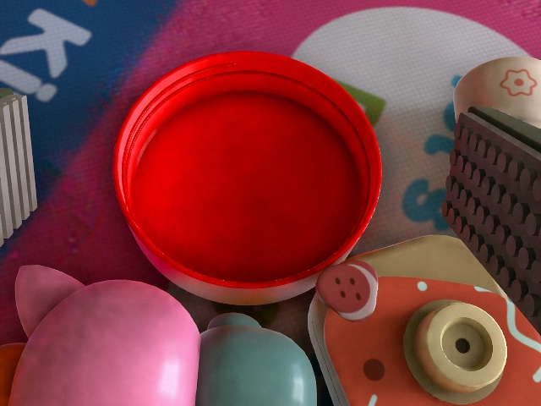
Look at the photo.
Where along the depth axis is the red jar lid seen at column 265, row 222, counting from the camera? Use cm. 15.2 cm from the camera.
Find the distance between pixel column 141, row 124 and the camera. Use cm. Maybe 15.1 cm.
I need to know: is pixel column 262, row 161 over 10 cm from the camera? Yep
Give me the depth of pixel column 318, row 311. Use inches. About 5.0 in.
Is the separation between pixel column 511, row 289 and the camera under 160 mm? Yep
